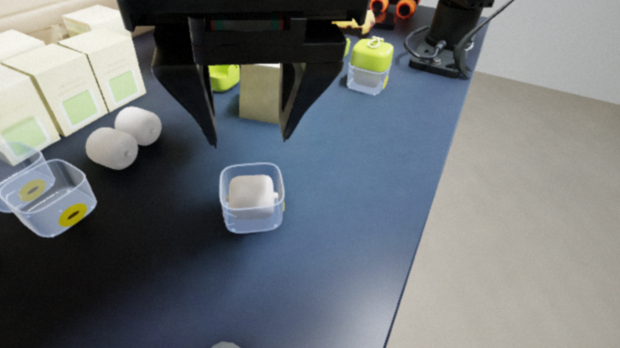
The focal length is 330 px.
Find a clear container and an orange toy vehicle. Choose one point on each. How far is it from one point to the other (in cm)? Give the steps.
Clear container: pixel (43, 192), depth ≈ 26.6 cm
Orange toy vehicle: pixel (407, 1), depth ≈ 61.0 cm
Difference in the image plane ≈ 51.4 cm
Depth difference = 61.0 − 26.6 = 34.4 cm
Distance = √(difference in the image plane² + depth difference²) = √(51.4² + 34.4²) = 61.8 cm
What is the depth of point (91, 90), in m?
0.340
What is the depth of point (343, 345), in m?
0.194
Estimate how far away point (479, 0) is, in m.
0.442
